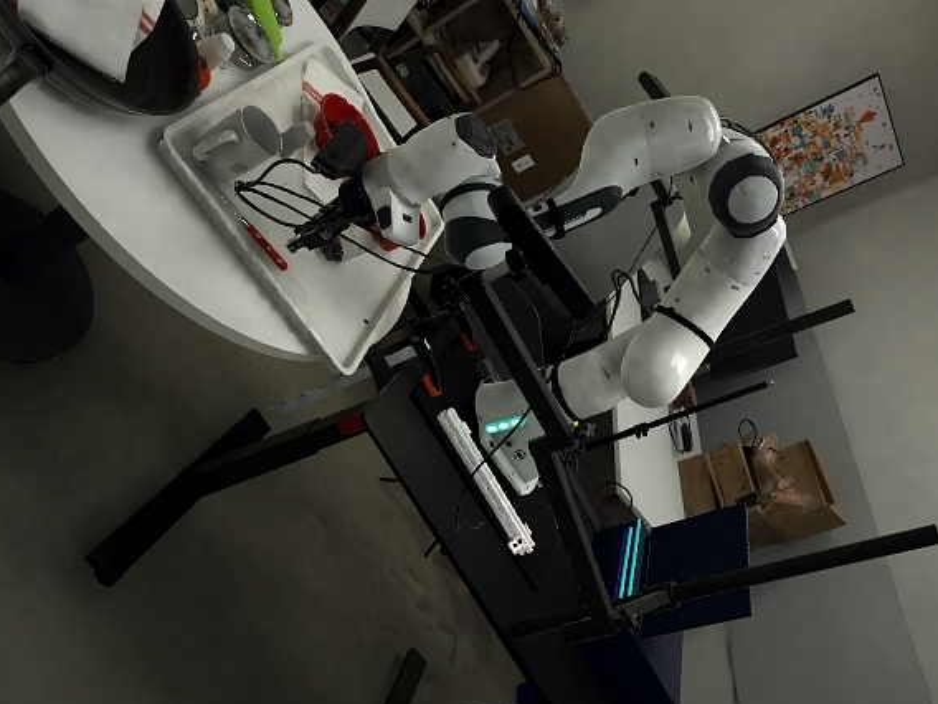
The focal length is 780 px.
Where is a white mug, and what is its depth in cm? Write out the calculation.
Pixel: (253, 128)
Edge pixels: (203, 168), (274, 121)
Apparent span = √((274 − 203)² + (168 − 121)²) = 85 px
Actual span ≈ 12.8 cm
Depth = focal length × actual span / apparent span = 780 × 12.8 / 85 = 117.5 cm
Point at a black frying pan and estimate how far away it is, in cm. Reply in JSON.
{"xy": [147, 80], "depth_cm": 111.9}
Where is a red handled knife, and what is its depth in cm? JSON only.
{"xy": [253, 233], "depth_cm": 119.6}
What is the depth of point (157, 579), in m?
1.695
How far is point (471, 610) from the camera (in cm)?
270.3
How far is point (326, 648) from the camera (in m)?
2.054
